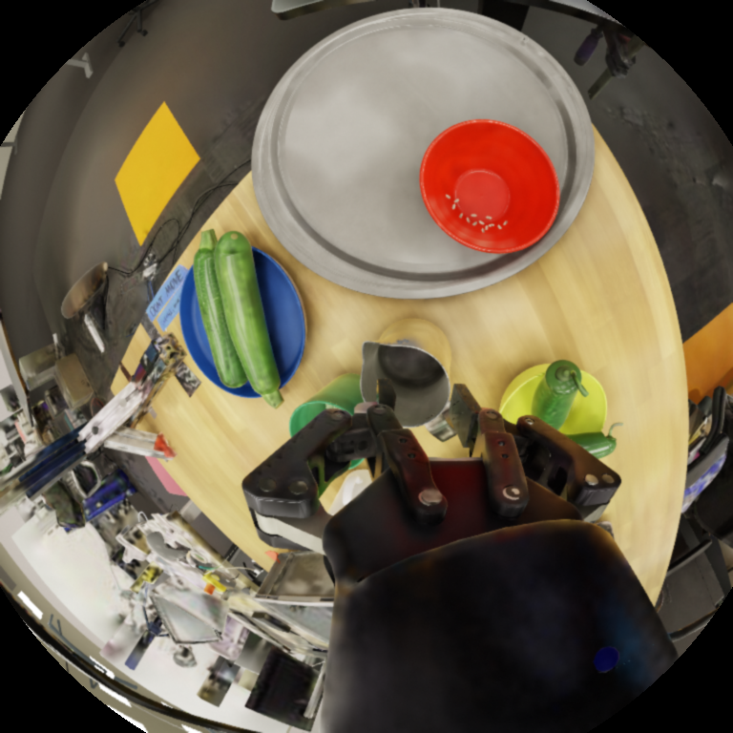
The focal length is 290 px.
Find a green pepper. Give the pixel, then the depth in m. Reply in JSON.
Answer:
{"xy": [555, 411], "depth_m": 0.213}

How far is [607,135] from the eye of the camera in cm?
57.7

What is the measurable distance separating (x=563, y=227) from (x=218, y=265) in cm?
32.5

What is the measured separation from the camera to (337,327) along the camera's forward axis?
0.31 m

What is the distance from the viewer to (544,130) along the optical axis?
0.18 meters

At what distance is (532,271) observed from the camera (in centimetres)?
23.8

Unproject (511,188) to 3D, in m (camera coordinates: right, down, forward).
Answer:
(0.129, -0.159, 0.207)

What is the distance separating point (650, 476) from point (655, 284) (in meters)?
0.29

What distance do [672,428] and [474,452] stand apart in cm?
39.4

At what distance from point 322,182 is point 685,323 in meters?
1.50

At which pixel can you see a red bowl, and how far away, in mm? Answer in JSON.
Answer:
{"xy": [505, 195], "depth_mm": 214}

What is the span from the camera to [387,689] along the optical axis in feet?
0.07

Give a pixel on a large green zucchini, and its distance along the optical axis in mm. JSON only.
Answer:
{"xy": [243, 324], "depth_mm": 269}

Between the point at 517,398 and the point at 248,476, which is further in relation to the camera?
the point at 517,398

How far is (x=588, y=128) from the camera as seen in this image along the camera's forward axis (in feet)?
0.51

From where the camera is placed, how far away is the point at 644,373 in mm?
235

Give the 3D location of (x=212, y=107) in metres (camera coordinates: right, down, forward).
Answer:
(-0.716, -1.204, 0.855)

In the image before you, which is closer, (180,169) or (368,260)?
(368,260)

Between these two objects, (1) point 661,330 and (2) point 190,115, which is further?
(2) point 190,115

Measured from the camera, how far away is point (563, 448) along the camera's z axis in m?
0.10
